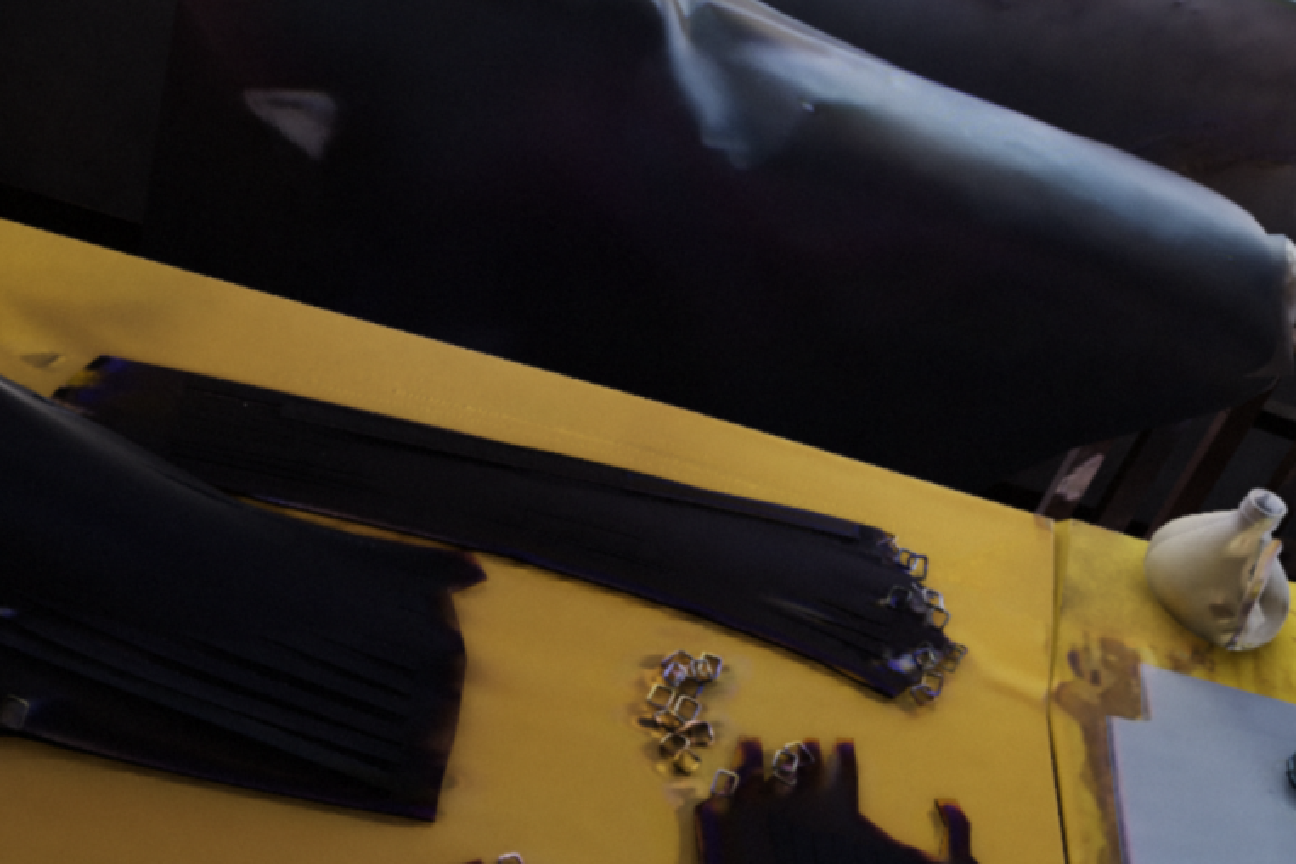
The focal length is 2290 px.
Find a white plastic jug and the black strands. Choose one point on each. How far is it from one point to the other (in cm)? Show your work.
White plastic jug: at (1215, 600), depth ≈ 234.3 cm
Black strands: at (800, 581), depth ≈ 222.8 cm
Offset in the image plane ≈ 43.1 cm
Depth offset = 234.3 - 222.8 = 11.5 cm
Distance = √(offset in the image plane² + depth offset²) = √(43.1² + 11.5²) = 44.6 cm
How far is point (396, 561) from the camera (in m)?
2.10
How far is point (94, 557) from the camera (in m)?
1.93
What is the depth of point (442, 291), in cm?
282.2
